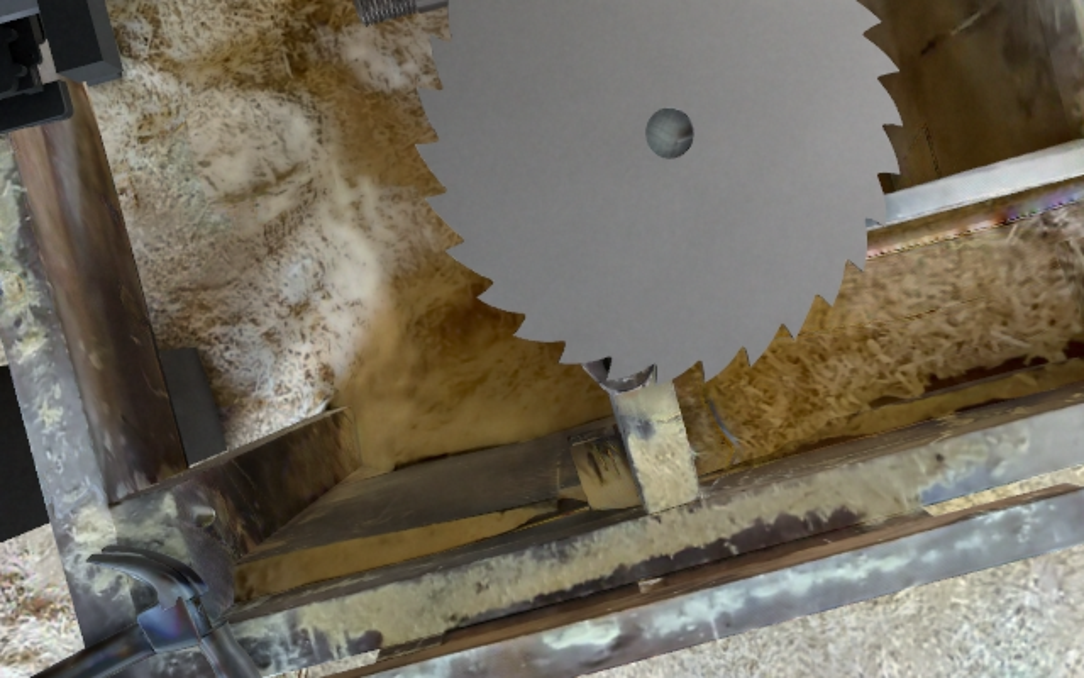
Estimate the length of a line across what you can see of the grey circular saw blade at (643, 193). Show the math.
Real size ≈ 27.9 cm
Edges: (442, 193), (883, 193)
Apparent size = 883 - 442 = 441 px
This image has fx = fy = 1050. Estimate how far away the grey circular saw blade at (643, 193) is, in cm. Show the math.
Distance = focal length × real size / apparent size = 1050 × 27.9 / 441 = 66.4 cm
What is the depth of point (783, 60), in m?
0.642
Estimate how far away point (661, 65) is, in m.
0.627
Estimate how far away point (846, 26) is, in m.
0.648
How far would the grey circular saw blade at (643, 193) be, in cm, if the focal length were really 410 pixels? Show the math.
Distance = focal length × real size / apparent size = 410 × 27.9 / 441 = 25.9 cm
